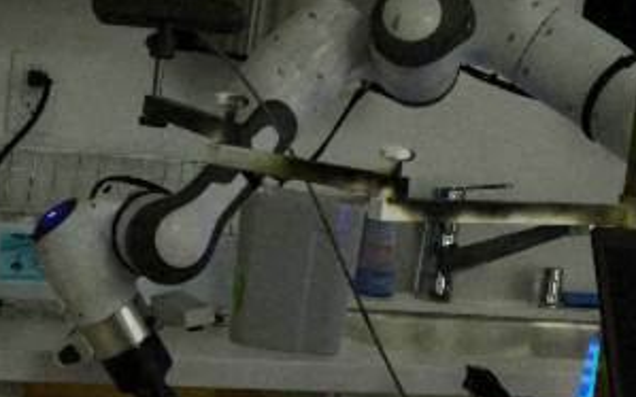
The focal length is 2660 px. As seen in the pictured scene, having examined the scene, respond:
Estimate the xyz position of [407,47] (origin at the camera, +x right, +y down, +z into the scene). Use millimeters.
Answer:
(103, -174, 3089)

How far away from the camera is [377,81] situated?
3.214m

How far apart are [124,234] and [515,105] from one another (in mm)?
1308

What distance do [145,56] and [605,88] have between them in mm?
1019

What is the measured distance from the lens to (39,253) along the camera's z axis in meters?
3.086

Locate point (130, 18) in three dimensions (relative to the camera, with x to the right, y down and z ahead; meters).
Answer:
(-0.207, -0.200, 2.951)

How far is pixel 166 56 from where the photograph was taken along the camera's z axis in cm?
293.0

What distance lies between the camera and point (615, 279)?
258.0 cm

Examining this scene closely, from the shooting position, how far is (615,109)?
3.068 metres

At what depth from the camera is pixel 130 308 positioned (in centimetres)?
310.4

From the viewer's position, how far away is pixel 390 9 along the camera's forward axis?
121.91 inches

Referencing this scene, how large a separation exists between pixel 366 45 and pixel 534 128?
43.70 inches

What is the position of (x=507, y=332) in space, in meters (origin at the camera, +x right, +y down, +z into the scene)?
(0.295, 0.209, 4.159)

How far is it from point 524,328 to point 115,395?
0.849m

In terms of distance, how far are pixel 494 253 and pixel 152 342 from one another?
106.2 centimetres

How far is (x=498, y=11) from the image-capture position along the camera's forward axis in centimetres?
314.5

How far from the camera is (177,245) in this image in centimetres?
302.3
